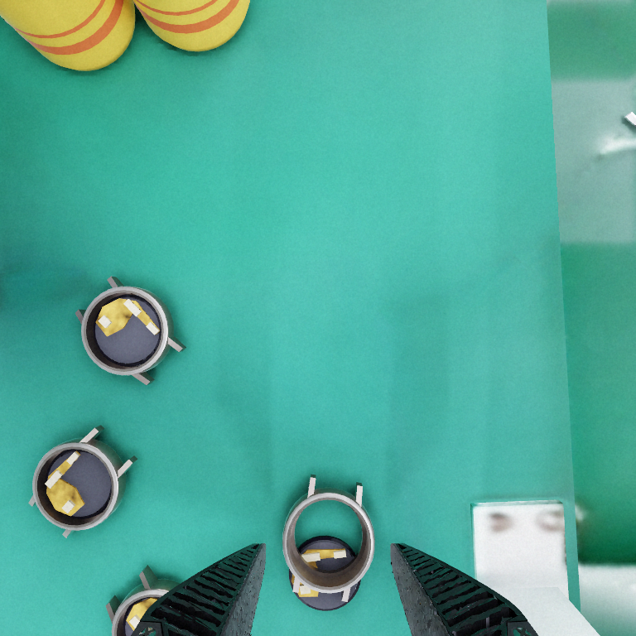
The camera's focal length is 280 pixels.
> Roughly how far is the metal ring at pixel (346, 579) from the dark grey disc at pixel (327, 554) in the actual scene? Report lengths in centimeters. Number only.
1.3
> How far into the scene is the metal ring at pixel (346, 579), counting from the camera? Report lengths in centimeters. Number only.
13.5
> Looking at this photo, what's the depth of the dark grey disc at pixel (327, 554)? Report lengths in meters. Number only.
0.142
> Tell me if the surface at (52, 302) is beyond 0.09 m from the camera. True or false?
true
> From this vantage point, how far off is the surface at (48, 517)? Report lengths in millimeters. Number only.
141
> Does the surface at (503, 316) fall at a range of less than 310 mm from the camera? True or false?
true
